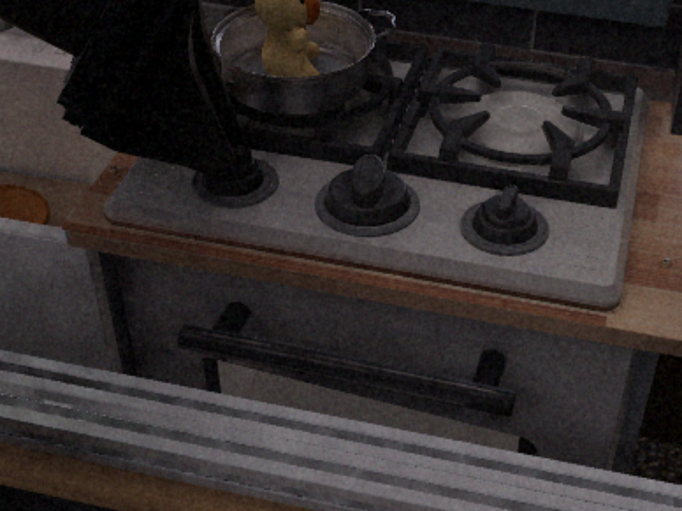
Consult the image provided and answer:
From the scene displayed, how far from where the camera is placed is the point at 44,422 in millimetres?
490

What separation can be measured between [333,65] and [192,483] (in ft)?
1.030

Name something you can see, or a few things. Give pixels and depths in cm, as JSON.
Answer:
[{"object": "yellow stuffed duck", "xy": [287, 55], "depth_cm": 65.8}, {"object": "stove knob", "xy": [248, 179], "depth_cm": 62.5}]

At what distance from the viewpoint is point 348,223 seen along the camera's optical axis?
604 millimetres

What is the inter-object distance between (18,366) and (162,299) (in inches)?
6.77

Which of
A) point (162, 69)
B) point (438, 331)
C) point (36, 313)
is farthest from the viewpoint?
point (36, 313)

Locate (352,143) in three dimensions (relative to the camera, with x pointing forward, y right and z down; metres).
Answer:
(0.672, 0.007, -0.068)

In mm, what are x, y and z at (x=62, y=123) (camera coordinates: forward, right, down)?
(795, -196, -93)

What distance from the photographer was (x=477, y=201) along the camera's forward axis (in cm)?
62.5

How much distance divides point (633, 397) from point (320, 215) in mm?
204

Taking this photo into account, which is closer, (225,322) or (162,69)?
(162,69)

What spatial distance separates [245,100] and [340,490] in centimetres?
27.9

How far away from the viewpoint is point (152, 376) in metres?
0.740

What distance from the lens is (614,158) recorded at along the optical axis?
0.643m

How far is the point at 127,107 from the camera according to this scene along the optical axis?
57.1 centimetres

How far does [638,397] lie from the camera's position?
1.985 feet

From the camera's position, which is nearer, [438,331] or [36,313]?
[438,331]

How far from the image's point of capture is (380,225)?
60.4 centimetres
